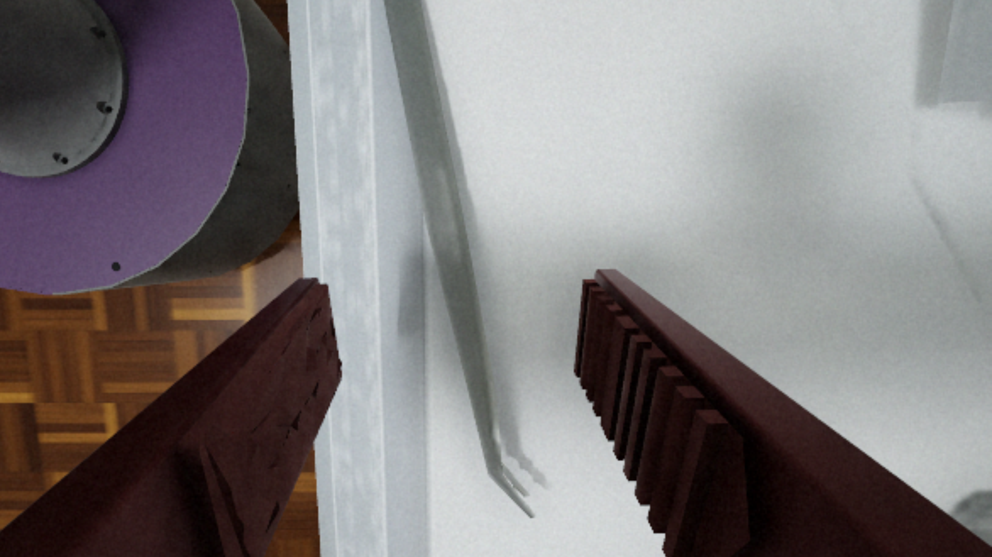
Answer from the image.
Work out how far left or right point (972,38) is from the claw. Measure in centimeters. Roughly 9.9 cm right.
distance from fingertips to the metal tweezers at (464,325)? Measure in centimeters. Estimated at 1.8 cm.
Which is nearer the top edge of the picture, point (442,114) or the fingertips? Point (442,114) is closer to the top edge than the fingertips.
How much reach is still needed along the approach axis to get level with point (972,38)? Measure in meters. Approx. 0.021 m.
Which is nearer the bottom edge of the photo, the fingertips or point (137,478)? Point (137,478) is closer to the bottom edge than the fingertips.
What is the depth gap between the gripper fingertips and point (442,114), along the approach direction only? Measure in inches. Around 1.3 in to go.
